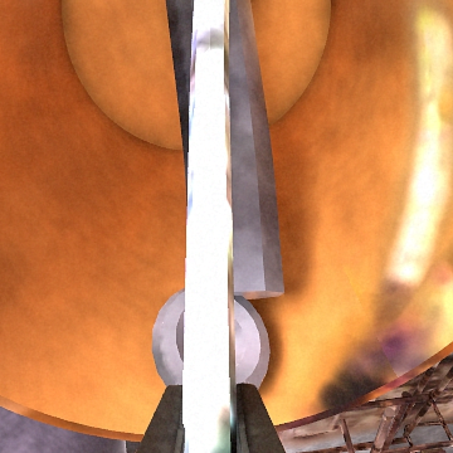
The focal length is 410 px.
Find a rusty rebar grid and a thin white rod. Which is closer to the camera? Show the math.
Rusty rebar grid: at (381, 437), depth: about 37.5 cm
Thin white rod: at (213, 390), depth: about 7.7 cm
Comparison: 7.7 < 37.5
Closer to the camera: thin white rod
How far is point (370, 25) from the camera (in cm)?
20.9
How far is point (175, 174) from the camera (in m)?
0.28
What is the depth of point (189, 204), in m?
0.10
